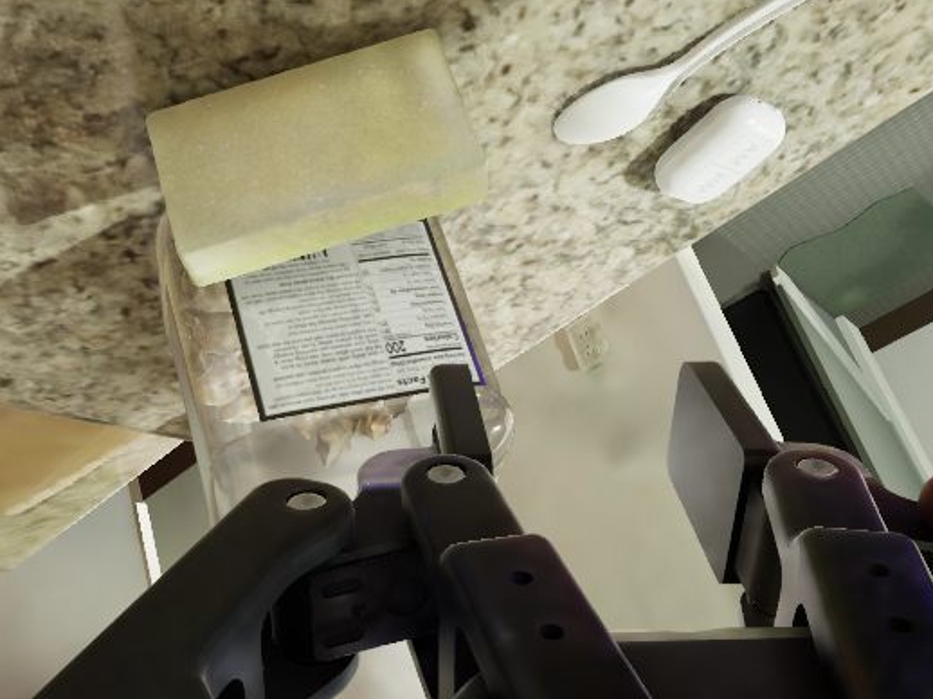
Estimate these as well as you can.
| the white spoon at x=649, y=87 target offset from fingertips | 8.3 cm to the right; 1.7 cm up; 29.1 cm forward |
| TCP correction for the yellow sponge at x=359, y=150 | 4.0 cm to the left; 0.6 cm up |
| the yellow sponge at x=359, y=150 camera depth | 35.3 cm |
| left or right from the gripper to pixel x=339, y=22 | Left |
| end effector advance needed to reach pixel x=339, y=22 | 23.5 cm |
